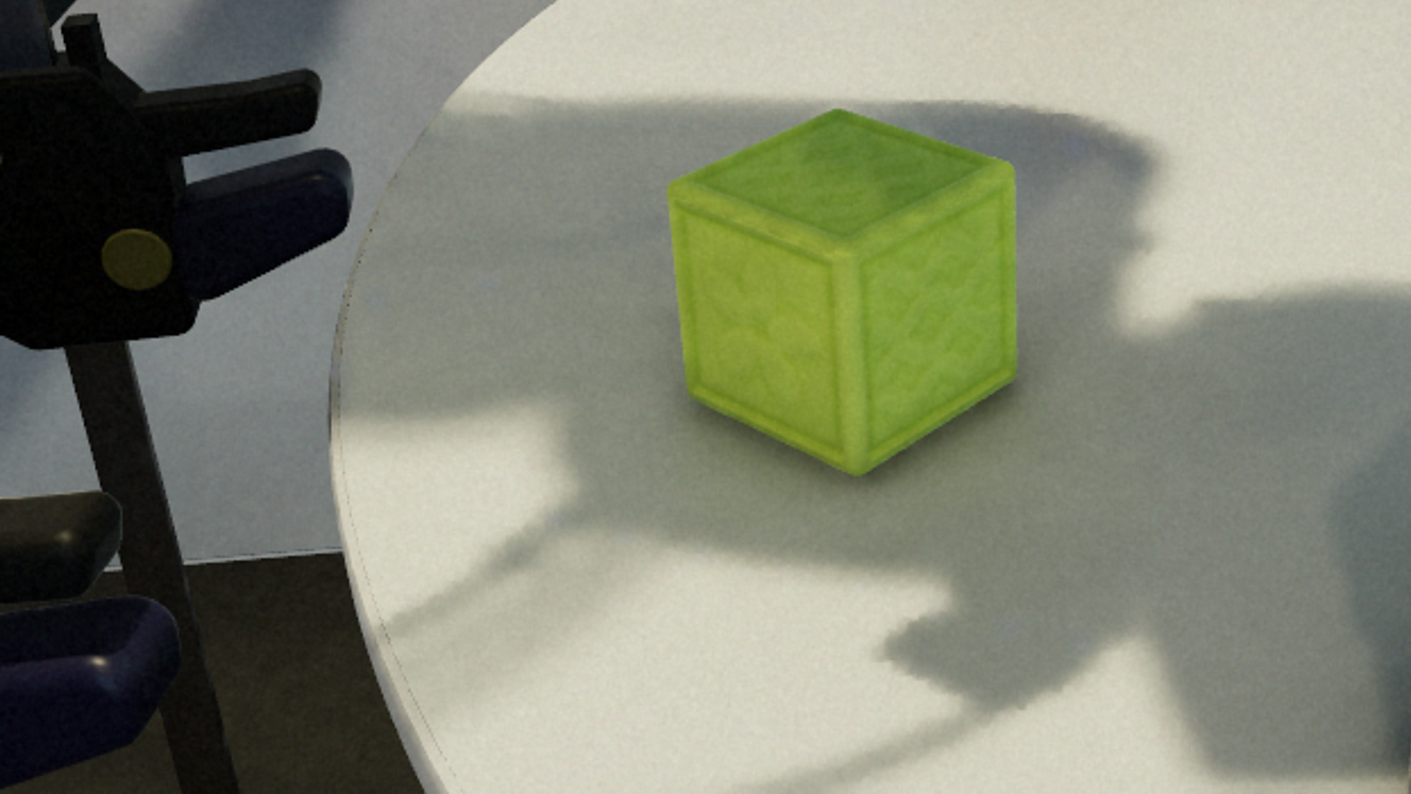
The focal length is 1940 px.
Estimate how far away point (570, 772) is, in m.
0.33
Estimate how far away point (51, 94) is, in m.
0.54
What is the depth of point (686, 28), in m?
0.66
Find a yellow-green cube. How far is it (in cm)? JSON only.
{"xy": [788, 241], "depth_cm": 38.8}
